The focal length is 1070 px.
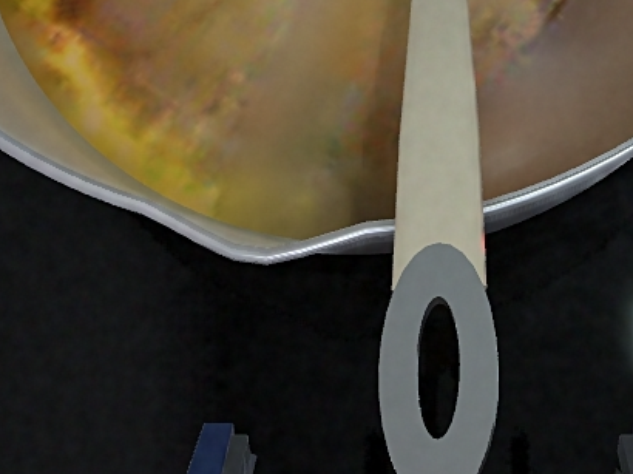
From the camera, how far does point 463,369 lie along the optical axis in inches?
6.59

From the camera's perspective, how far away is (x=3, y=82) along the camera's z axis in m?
0.262

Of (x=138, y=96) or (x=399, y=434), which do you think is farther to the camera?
(x=138, y=96)

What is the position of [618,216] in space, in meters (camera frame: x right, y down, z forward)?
(0.077, -0.005, 0.267)

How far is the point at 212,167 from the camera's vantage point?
271mm

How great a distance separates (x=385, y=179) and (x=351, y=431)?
6.3 centimetres

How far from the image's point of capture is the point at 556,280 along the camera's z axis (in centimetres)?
26.6

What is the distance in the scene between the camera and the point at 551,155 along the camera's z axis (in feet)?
0.857

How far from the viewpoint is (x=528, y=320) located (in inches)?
10.45

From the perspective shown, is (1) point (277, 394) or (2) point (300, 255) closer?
(2) point (300, 255)

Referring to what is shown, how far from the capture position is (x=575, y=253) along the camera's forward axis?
26.7 cm

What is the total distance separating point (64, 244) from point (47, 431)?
4.8cm

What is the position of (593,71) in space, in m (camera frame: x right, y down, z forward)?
(0.069, -0.041, 0.264)

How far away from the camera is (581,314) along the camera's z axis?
26.4 centimetres

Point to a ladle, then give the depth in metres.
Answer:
(443, 115), 0.200 metres

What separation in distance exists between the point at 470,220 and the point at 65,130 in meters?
0.127

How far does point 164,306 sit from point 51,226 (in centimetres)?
3.7

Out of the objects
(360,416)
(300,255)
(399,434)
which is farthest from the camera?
(360,416)
